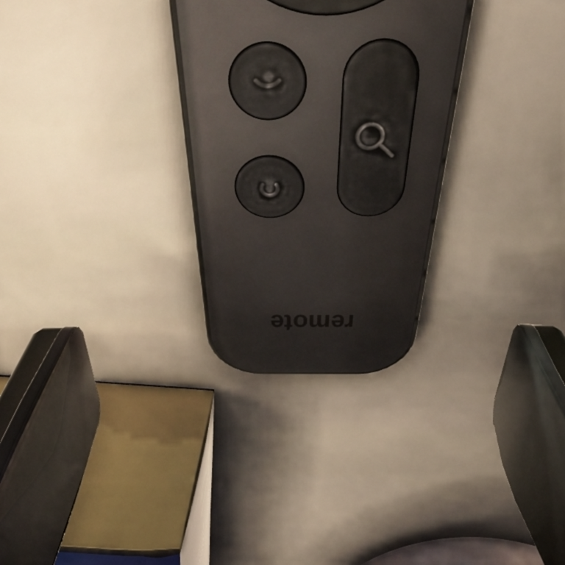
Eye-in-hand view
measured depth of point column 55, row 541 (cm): 8.3
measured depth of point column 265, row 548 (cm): 20.1
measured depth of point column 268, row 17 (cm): 9.2
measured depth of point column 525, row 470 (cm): 8.8
